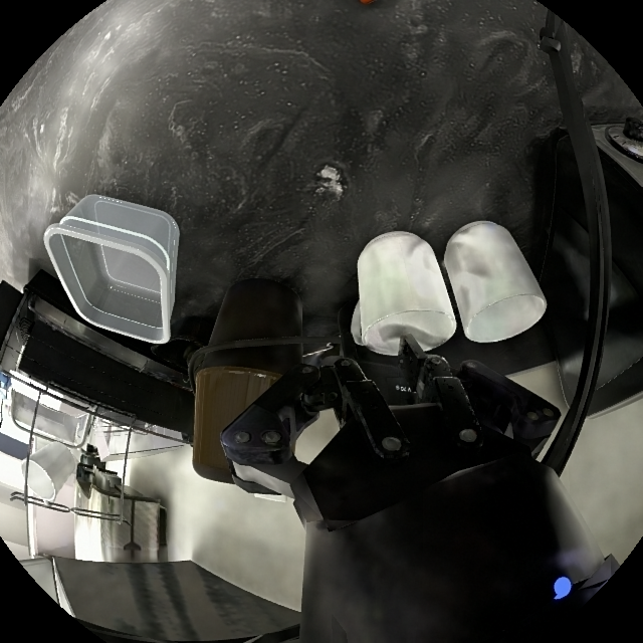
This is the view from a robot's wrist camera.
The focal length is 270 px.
Input: What's the camera depth reading for the white cup at <417, 285>? A rough figure will do. Write numbers in words.
Output: Eighteen centimetres.
Input: Check which of the white mug at <481, 268> and the black dish rack at <43, 309> is farther from the camera.
Output: The black dish rack.
Input: Estimate how far from the lens the point at <435, 472> is. A rough figure will do. Write numbers in words.
Output: Seven centimetres.
